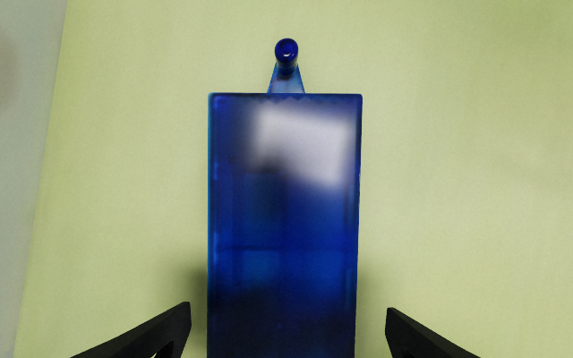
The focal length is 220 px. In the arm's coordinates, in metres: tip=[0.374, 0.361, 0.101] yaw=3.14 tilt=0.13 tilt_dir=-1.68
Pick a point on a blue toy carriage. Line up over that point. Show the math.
Blue toy carriage: at (302, 296)
Going straight down, the gripper lands at: (287, 307)
Error right in the image ≈ 0.007 m
Error up in the image ≈ 0.005 m
Image right, in the arm's axes = (cos(yaw), sin(yaw)) = (cos(3.14), sin(3.14)) = (-1.000, 0.002)
Image up, in the arm's axes = (-sin(yaw), cos(yaw)) = (-0.002, -1.000)
Move = error right × image right + error up × image up = 0.007 × (-1.000, 0.002) + 0.005 × (-0.002, -1.000) = (-0.007, -0.005) m
Target = tip + move = (0.374, 0.361) + (-0.007, -0.005) = (0.367, 0.356) m
Length of the move = √((-0.007)² + (-0.005)²) = 0.009 m
Lined up before moving (within 0.02 m)? 0.009 < 0.02, so yes
